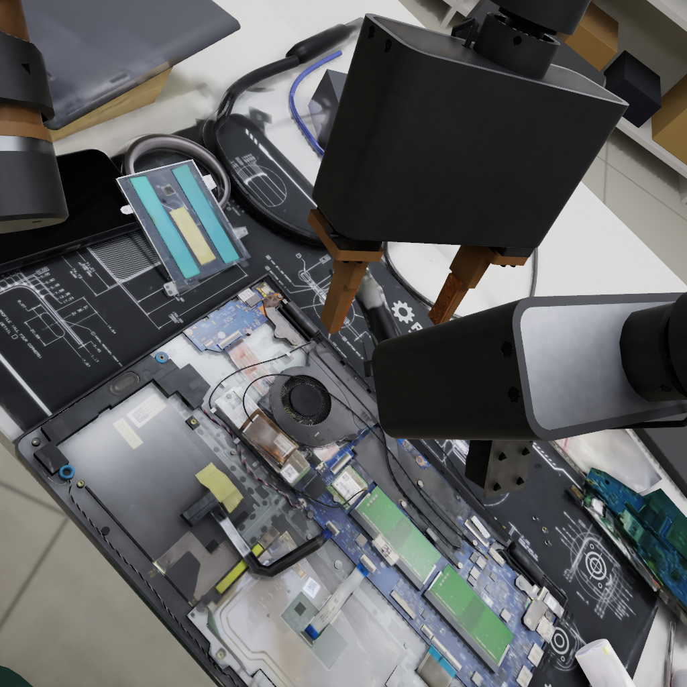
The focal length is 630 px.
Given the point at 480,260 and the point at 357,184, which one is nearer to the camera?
the point at 357,184

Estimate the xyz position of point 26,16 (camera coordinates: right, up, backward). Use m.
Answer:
(-0.229, 0.236, -0.453)

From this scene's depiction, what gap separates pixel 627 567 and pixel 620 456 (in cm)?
10.8

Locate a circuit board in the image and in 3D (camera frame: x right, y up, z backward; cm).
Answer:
(645,526), at (27.9, -17.0, -58.1)

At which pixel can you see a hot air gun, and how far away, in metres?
(320, 47), 0.720 metres

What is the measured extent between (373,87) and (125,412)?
0.271 meters

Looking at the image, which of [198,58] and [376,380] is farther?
[198,58]

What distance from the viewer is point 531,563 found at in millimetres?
500

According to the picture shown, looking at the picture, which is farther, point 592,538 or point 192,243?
point 592,538

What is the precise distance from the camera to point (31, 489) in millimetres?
1149

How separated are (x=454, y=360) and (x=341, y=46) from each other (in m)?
0.666

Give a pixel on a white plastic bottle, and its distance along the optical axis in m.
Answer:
(599, 667), 0.477 m

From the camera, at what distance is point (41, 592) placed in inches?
42.52

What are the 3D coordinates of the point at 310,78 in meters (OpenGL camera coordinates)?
(-0.037, 0.302, -0.718)

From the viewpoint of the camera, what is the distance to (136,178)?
50.0cm

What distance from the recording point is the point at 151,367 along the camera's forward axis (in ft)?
1.436

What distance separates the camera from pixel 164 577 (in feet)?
1.256

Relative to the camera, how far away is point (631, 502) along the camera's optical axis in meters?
0.592

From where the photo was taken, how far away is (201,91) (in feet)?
2.049

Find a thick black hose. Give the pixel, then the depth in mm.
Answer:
(217,151), 569 mm

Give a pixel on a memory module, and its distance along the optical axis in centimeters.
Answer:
(472, 617), 45.6 centimeters

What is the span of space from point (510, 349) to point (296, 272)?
0.375 metres
